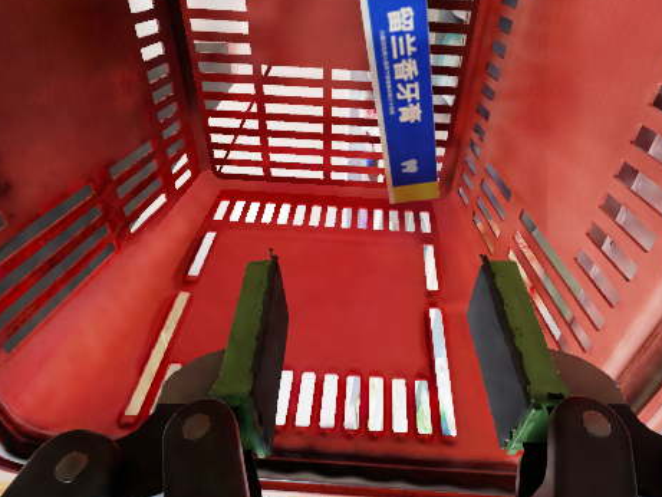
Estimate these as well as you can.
Question: Need the closer of the toothpaste box at <402, 99> and the red plastic basket at <36, 102> to the camera.
Answer: The red plastic basket

Question: Of the surface at <76, 39> and the surface at <599, 477>, which has the smaller depth?
Answer: The surface at <599, 477>

Question: How far is the surface at <506, 160> from me, looking through this camera?
Answer: Around 24.9 centimeters

Question: Please tell me the depth of the surface at <366, 298> as seen from the camera.
Answer: Around 29.1 centimeters

Question: Work out how far the surface at <217, 272> is from the camera's viewpoint.
Answer: Around 31.0 centimeters

Question: Using depth, how far is the red plastic basket at <36, 102> from the toothpaste box at <402, 99>?
Answer: Around 20.9 centimeters

